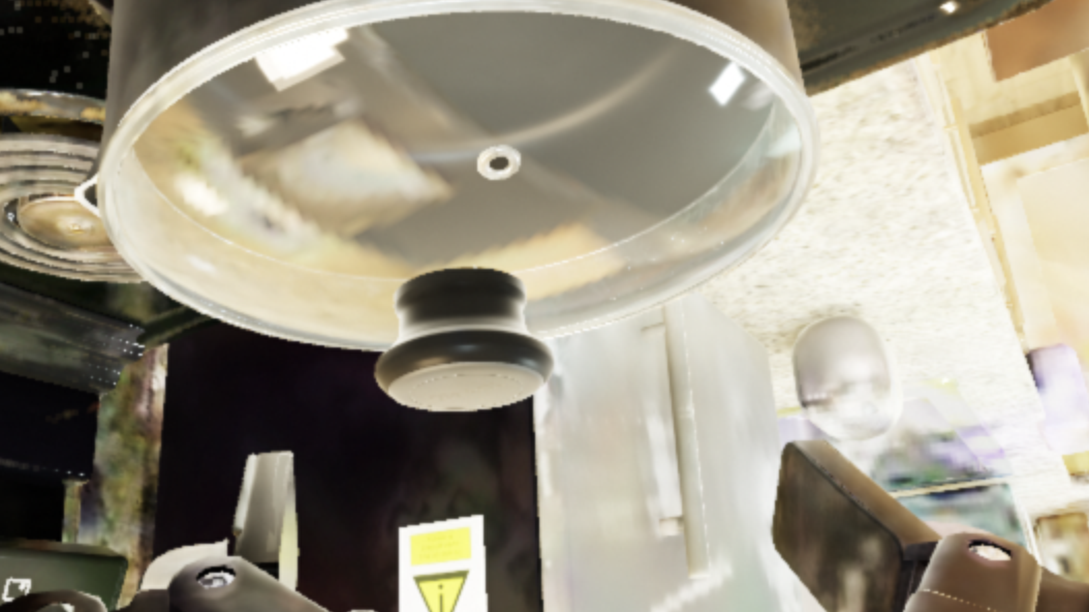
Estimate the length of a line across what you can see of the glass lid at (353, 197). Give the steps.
True size ≈ 19.9 cm
Opposite edges: (97, 197), (807, 197)
Size in pixels = 807 - 97 = 710 px
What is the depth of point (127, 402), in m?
0.768
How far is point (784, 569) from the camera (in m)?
0.754
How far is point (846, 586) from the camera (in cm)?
14.1
